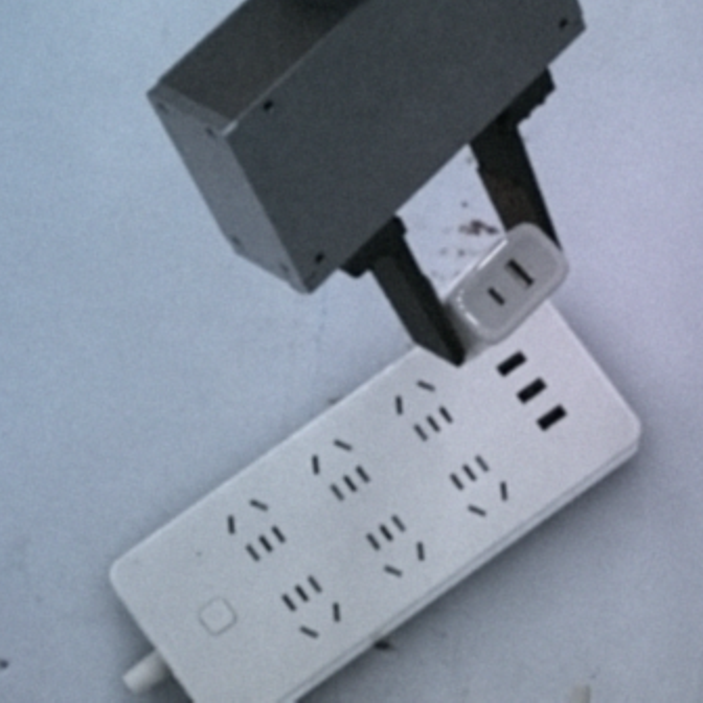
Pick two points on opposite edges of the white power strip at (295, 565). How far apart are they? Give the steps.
Physical size ≈ 23.1 cm
Edges: (127, 685), (590, 355)
Size in the image = √((590 - 127)² + (685 - 355)²) = 569 px
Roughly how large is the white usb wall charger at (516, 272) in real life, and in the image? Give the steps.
Physical size ≈ 4.9 cm
Edges: (457, 332), (550, 239)
Size in the image = √((550 - 457)² + (332 - 239)²) = 132 px
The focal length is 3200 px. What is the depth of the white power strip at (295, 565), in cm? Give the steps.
Distance = focal length × physical size / size in the image = 3200 × 23.1 / 569 = 129.9 cm
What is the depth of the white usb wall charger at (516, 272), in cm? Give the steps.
Distance = focal length × physical size / size in the image = 3200 × 4.9 / 132 = 118.8 cm
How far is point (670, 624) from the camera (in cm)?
133.3
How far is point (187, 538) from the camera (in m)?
1.300
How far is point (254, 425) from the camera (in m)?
1.342
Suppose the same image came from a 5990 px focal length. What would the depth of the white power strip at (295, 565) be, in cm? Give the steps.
Distance = focal length × physical size / size in the image = 5990 × 23.1 / 569 = 243.2 cm
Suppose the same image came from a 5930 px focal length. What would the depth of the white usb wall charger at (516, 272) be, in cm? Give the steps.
Distance = focal length × physical size / size in the image = 5930 × 4.9 / 132 = 220.1 cm
